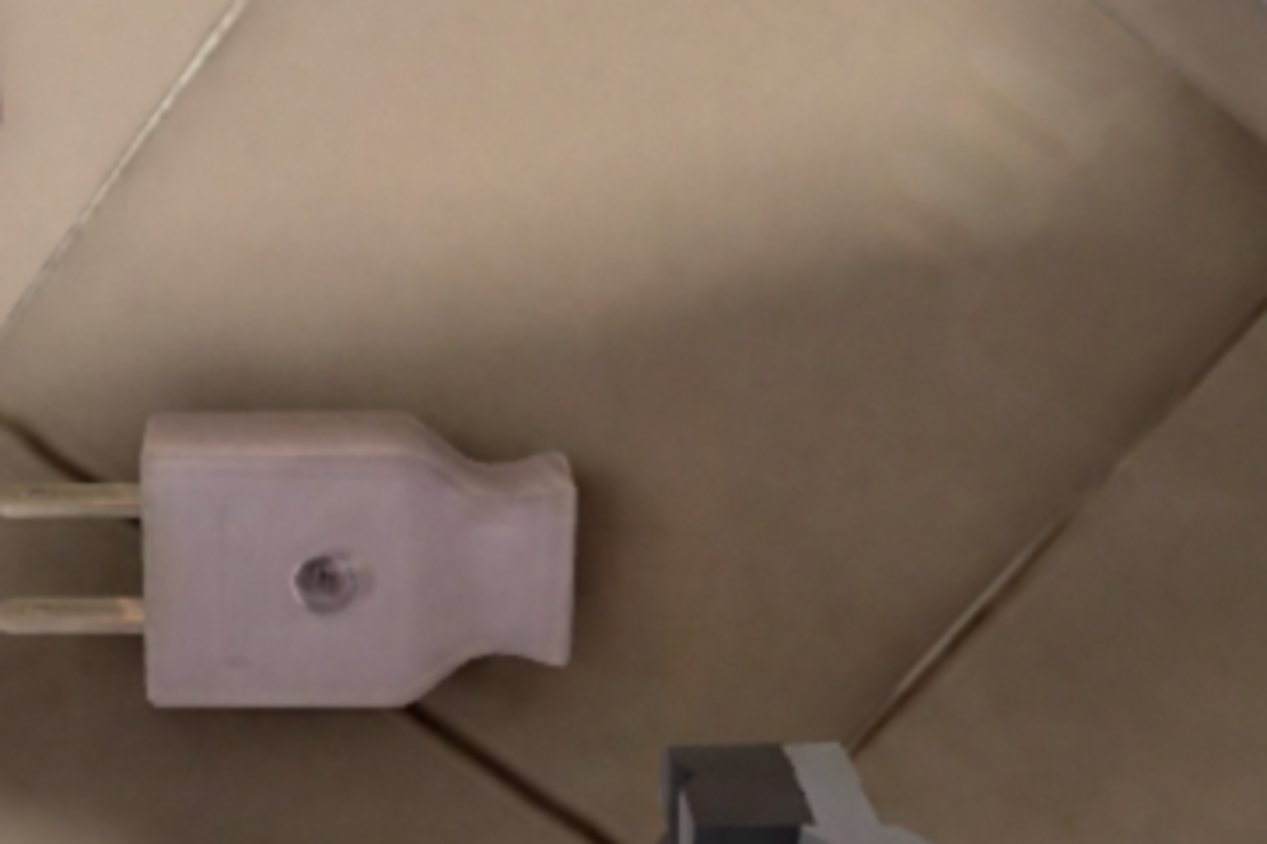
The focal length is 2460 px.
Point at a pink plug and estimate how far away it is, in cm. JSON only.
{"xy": [229, 604], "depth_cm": 24.4}
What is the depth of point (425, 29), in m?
0.24
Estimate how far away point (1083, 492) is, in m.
0.26
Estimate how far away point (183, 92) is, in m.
0.24
